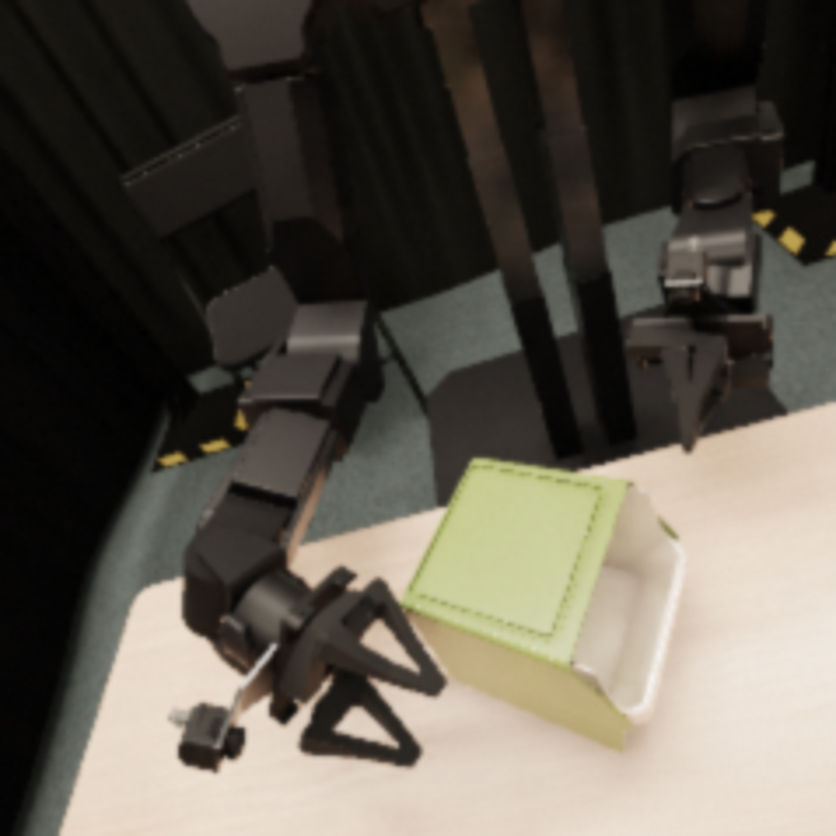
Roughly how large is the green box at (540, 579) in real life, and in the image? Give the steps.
Real size ≈ 17.2 cm
Edges: (434, 533), (671, 637)
Size in the image = √((671 - 434)² + (637 - 533)²) = 259 px
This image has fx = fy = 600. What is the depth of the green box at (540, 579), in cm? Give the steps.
Distance from the camera = focal length · real size / size in the image = 600 · 17.2 / 259 = 39.8 cm
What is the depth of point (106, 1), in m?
1.55
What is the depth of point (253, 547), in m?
0.44
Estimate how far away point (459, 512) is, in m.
0.45
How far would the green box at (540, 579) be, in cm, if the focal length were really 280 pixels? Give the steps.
Distance from the camera = focal length · real size / size in the image = 280 · 17.2 / 259 = 18.6 cm
